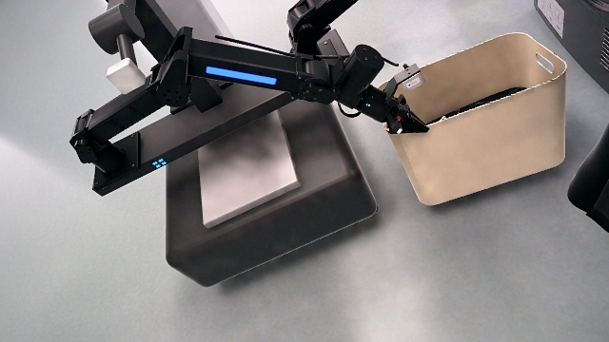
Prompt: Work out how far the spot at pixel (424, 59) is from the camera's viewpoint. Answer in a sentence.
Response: Looking through the camera, the spot at pixel (424, 59) is about 1.363 m away.

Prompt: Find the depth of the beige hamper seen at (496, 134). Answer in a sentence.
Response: Along the camera's viewing axis, the beige hamper seen at (496, 134) is 0.853 m out.

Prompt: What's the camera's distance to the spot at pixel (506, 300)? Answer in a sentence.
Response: Along the camera's viewing axis, the spot at pixel (506, 300) is 0.853 m out.

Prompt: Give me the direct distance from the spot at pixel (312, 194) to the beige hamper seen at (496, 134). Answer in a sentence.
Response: In the real scene, the spot at pixel (312, 194) and the beige hamper seen at (496, 134) are separated by 0.398 m, point to point.

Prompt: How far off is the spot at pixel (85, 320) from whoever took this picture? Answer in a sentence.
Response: From the viewpoint of this photo, the spot at pixel (85, 320) is 1.282 m away.

